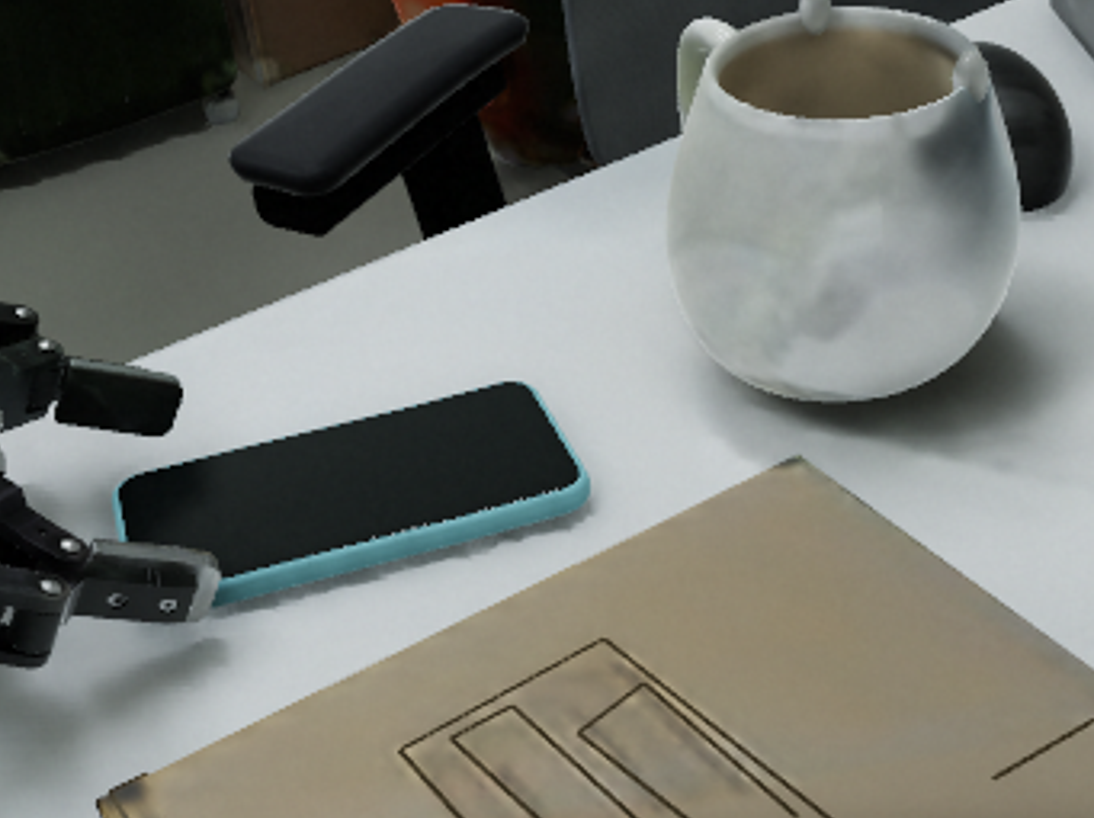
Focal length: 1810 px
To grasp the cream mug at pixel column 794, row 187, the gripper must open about 11.0 centimeters.
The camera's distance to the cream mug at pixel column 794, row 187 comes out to 54.2 centimeters.
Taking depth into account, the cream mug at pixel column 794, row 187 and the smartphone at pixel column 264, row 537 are 19.1 centimeters apart.
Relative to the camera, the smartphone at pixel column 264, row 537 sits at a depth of 54.8 centimeters.
